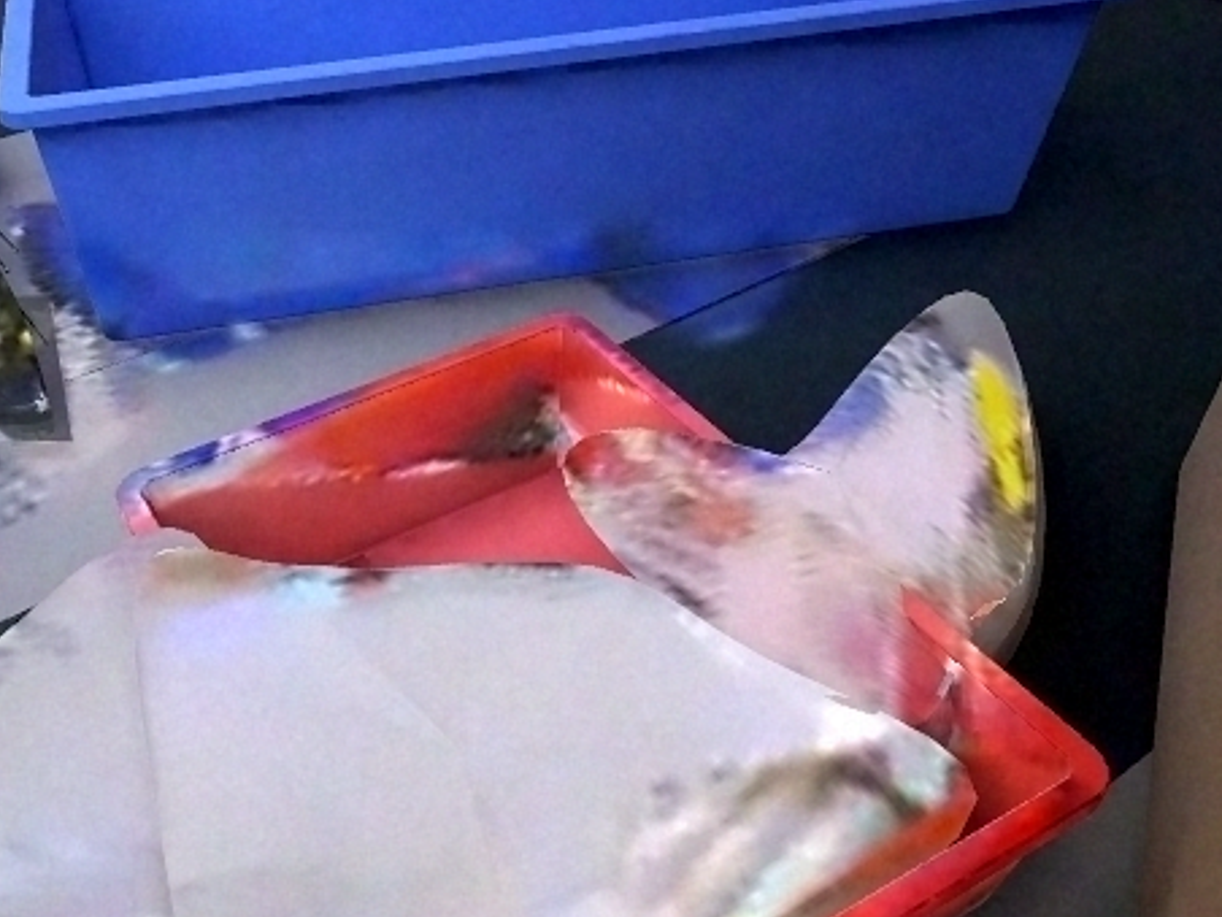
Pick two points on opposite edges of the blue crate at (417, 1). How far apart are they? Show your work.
Physical size: about 57.5 cm
Opposite edges: (11, 129), (1094, 21)
Size in the image = sqrt((1094 - 11)^2 + (129 - 21)^2) = 1088 px
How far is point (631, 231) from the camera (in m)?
0.73
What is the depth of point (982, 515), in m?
0.48
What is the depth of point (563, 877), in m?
0.36
